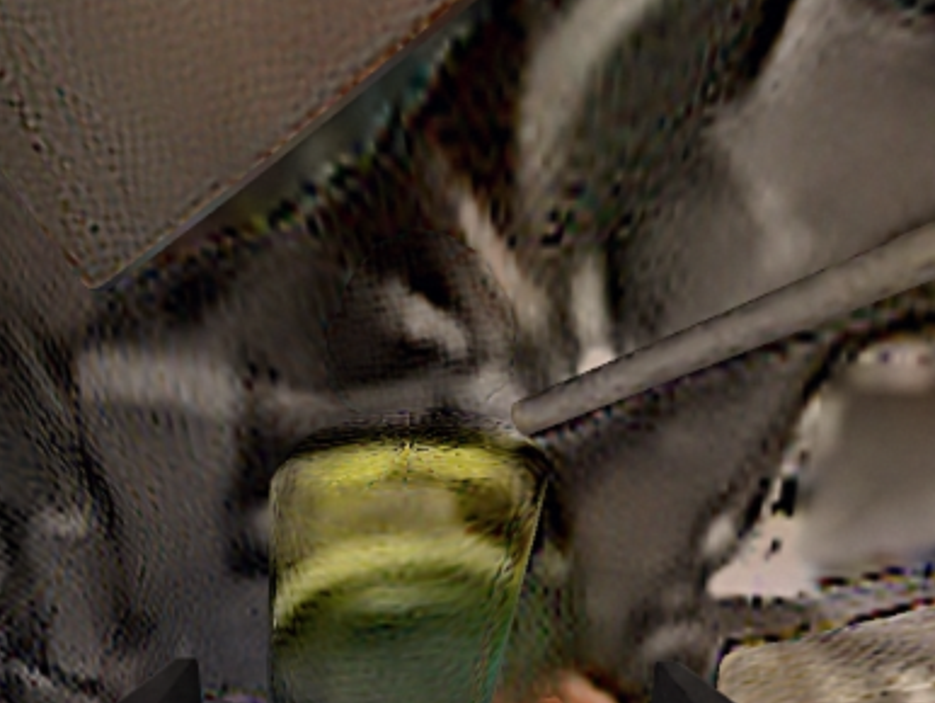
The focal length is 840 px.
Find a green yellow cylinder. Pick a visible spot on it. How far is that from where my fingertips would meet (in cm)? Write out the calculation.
Where the fingertips would meet: pixel (424, 699), depth ~ 11.2 cm
Green yellow cylinder: pixel (362, 689), depth ~ 11.0 cm
Forward = object depth - fingertip depth = 11.0 - 11.2 = -0.2 cm
Right of the fingertips ~ -0.8 cm
Down from the fingertips ~ -0.2 cm
Total distance = sqrt(forward**2 + right**2 + down**2) = sqrt((-0.2)**2 + (-0.8)**2 + (-0.2)**2) = 0.8 cm
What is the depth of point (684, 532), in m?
0.145
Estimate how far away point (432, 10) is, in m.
0.086
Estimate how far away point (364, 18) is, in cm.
8.8
